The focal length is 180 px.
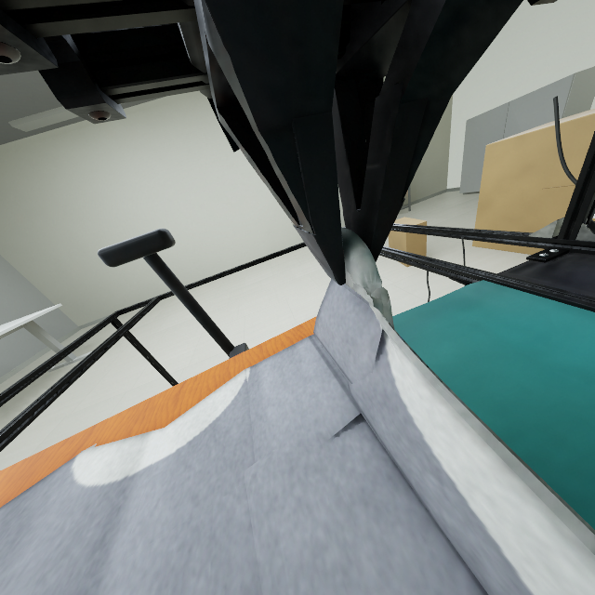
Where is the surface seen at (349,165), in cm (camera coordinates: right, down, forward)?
(2.2, -5.5, 7.7)

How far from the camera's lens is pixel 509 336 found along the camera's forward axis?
0.21m

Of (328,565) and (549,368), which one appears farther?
(549,368)

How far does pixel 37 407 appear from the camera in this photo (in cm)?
35.9

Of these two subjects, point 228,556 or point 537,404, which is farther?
point 537,404

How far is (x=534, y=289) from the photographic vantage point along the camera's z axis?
9.16 inches

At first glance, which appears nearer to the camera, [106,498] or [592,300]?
[106,498]

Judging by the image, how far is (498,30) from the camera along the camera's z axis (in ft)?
0.14

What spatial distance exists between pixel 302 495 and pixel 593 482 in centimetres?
19.1

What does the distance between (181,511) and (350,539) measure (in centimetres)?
8.1

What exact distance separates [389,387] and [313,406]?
49 millimetres

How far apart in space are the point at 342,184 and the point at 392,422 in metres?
0.10

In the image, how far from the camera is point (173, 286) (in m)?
0.27

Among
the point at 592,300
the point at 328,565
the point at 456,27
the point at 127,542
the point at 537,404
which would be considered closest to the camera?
the point at 456,27

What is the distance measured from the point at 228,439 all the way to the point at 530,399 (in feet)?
0.81

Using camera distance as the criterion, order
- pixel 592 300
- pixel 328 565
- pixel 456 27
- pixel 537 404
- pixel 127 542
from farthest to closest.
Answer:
pixel 592 300 > pixel 537 404 > pixel 127 542 > pixel 328 565 > pixel 456 27

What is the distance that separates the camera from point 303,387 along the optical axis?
11.5 cm

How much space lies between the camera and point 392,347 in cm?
6.9

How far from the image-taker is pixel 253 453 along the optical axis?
102mm

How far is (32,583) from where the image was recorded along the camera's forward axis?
8.4 centimetres

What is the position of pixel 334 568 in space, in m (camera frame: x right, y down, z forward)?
(0.012, 0.090, 0.061)

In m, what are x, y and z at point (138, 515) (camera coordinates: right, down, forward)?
(-0.080, 0.111, 0.094)

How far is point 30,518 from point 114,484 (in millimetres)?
51
